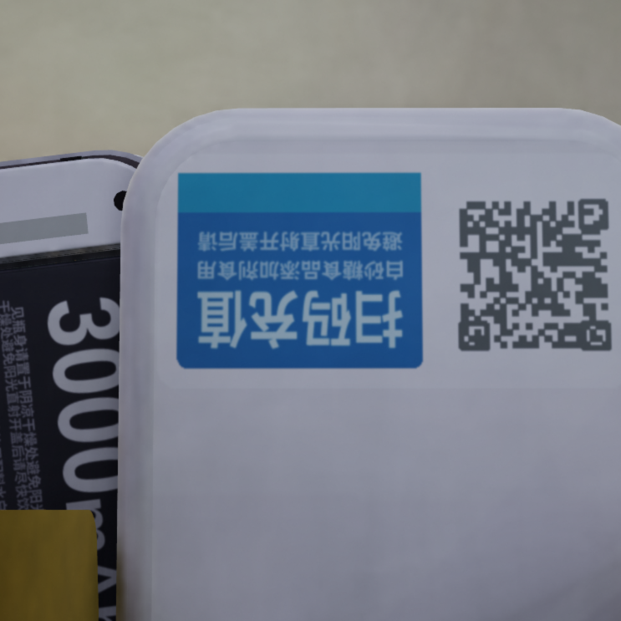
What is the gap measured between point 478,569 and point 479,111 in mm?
47

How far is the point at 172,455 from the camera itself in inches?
3.36

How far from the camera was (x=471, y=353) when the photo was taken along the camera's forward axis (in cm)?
8.6

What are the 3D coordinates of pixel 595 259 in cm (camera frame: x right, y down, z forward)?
(2.9, -0.5, 8.6)

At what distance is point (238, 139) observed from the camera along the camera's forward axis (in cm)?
8.6

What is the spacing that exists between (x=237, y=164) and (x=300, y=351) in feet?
0.067

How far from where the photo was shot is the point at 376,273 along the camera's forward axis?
86 mm

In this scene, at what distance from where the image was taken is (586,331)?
86 mm

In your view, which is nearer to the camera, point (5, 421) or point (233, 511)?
point (233, 511)

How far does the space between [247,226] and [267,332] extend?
0.036 feet

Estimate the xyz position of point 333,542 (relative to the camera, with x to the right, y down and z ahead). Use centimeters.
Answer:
(0.2, 2.3, 8.5)

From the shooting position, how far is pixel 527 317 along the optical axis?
0.281 feet

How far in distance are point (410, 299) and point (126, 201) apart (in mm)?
31

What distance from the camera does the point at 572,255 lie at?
0.086 meters

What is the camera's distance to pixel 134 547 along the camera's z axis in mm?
86

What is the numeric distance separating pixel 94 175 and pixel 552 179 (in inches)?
2.54

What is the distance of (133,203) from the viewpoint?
0.086m

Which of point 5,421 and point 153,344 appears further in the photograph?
point 5,421

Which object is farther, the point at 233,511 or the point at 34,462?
the point at 34,462

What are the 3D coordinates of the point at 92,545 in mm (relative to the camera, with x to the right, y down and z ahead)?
(-22, 24, 86)
